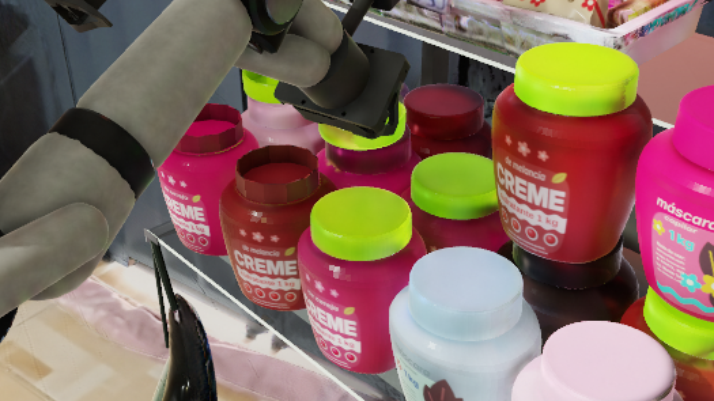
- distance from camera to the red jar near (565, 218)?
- 65.8 cm
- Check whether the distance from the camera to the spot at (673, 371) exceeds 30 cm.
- Yes
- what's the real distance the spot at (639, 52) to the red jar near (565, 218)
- 23.7 cm
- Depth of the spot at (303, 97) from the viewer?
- 72.3 cm
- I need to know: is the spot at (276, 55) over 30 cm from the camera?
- Yes
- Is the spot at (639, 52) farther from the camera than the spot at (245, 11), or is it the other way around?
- The spot at (639, 52)
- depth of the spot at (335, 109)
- 70.8 cm
